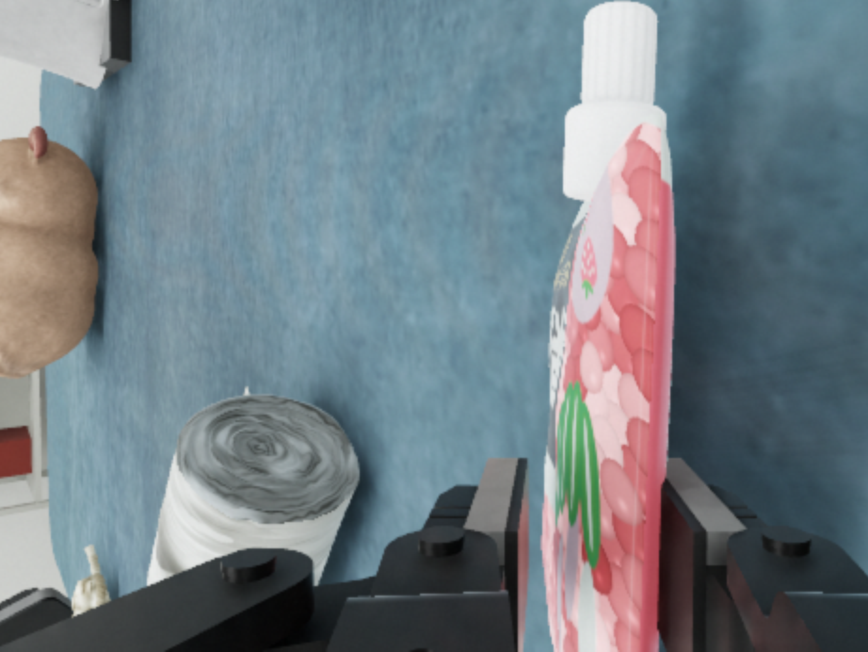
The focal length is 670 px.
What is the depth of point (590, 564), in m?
0.10
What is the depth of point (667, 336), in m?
0.10
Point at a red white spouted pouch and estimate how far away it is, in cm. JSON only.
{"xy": [580, 526], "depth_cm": 10.1}
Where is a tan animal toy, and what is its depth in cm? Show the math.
Location: (10, 238)
Edges: (14, 138), (14, 378)
Size in the image = 378 - 138 = 240 px
Physical size ~ 22.1 cm
Distance = focal length * physical size / size in the image = 670 * 22.1 / 240 = 61.7 cm
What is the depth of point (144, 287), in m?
0.53
